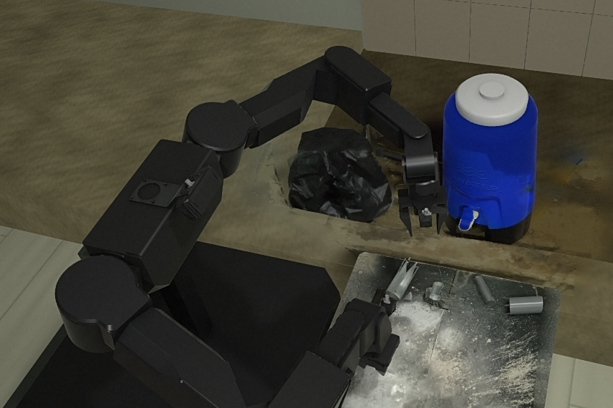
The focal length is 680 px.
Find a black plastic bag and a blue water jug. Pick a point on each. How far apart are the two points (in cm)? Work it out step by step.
Black plastic bag: pixel (331, 187), depth ≈ 184.9 cm
Blue water jug: pixel (480, 179), depth ≈ 170.9 cm
Gap across the image ≈ 37.8 cm
Depth gap = 184.9 - 170.9 = 14.0 cm
Straight-line distance = √(gap across the image² + depth gap²) = √(37.8² + 14.0²) = 40.3 cm
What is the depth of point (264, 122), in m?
1.374
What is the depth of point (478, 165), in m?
1.682
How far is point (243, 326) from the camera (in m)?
1.632
